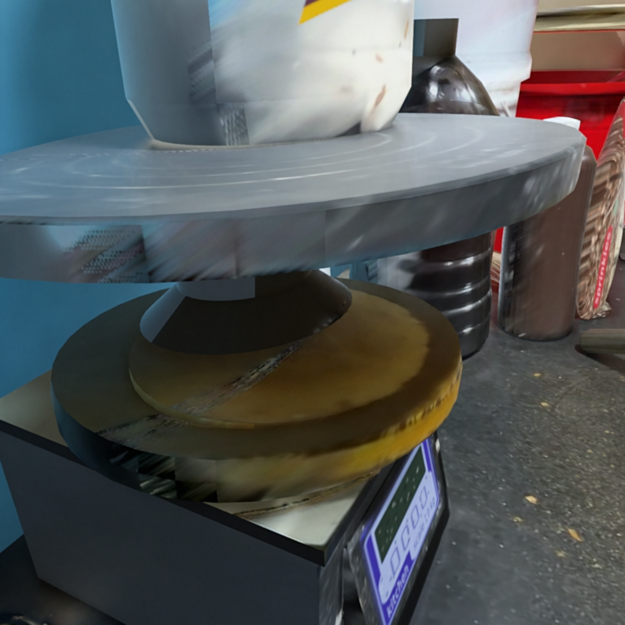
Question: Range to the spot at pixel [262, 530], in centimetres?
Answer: 22.4 centimeters.

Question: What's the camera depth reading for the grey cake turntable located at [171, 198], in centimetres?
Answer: 16.1 centimeters.

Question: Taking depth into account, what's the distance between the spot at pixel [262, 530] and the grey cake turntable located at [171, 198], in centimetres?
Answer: 13.3 centimeters.

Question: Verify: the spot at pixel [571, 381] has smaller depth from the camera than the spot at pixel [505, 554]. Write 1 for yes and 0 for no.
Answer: 0

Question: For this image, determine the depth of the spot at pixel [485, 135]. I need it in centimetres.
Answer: 23.8 centimeters.

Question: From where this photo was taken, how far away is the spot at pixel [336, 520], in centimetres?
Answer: 22.6 centimeters.

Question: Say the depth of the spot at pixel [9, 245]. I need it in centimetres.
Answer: 15.5 centimeters.

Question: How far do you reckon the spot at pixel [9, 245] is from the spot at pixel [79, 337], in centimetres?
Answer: 17.2 centimeters.

